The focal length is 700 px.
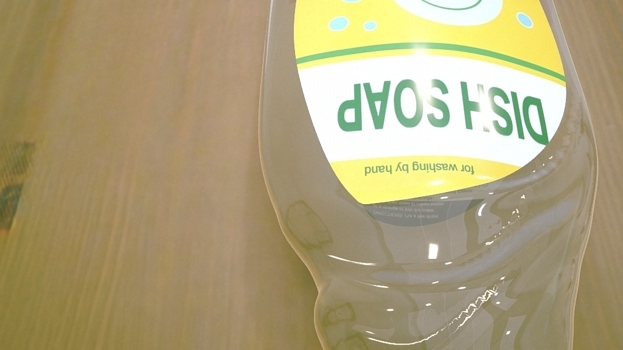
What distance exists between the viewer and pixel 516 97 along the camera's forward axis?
0.652 ft

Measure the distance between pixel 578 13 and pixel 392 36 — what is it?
4.93 inches

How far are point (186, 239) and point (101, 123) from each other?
59 mm

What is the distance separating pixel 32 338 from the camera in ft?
0.667

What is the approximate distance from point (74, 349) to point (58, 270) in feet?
0.089

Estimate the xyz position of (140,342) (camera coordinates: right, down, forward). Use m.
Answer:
(-0.049, 0.048, 0.203)

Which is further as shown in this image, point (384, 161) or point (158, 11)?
point (158, 11)

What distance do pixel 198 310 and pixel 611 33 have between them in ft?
0.648

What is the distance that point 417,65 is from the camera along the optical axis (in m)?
0.198

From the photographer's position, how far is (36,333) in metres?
0.204

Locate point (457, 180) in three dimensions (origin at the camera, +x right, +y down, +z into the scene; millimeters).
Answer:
(37, 1, 179)

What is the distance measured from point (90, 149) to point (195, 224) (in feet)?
0.162

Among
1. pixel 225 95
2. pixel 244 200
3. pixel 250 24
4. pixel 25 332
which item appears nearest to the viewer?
pixel 25 332

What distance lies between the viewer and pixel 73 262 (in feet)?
0.715

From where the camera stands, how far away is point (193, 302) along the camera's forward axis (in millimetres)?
211

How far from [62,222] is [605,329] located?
0.560ft

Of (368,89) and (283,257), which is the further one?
(283,257)

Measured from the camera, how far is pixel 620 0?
0.296 metres

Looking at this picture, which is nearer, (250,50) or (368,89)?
(368,89)

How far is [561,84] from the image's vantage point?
0.211 m

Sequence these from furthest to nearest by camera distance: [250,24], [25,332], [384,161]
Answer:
[250,24]
[25,332]
[384,161]

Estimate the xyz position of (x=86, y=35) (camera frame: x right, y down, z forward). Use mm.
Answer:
(-89, -55, 277)

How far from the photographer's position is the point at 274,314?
0.686 ft
